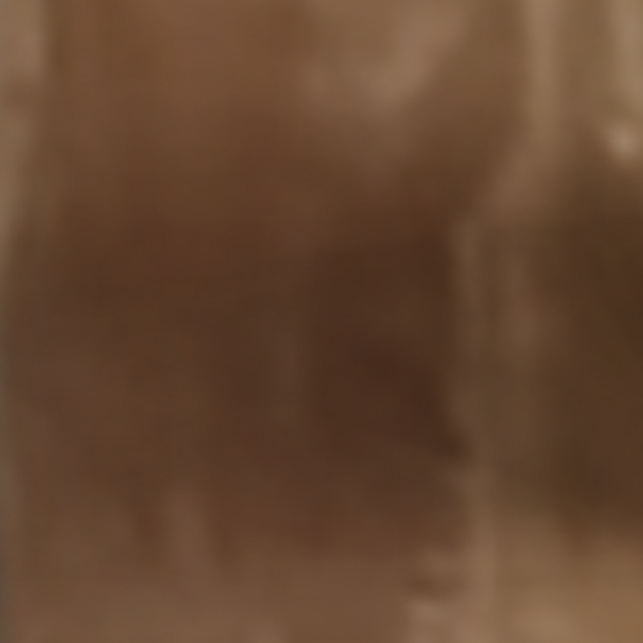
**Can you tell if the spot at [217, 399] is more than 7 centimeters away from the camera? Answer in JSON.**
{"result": true}

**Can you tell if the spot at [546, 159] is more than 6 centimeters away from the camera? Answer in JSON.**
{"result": true}

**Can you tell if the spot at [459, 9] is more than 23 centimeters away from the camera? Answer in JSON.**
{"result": false}

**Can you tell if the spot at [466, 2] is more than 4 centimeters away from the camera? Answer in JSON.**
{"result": true}

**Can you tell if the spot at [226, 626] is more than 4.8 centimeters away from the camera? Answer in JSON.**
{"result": true}

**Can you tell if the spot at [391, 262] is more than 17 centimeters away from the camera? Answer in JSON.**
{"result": false}

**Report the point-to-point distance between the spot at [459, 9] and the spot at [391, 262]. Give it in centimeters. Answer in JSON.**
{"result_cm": 2.0}

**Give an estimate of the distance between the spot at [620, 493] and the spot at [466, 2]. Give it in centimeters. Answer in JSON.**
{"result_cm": 3.9}

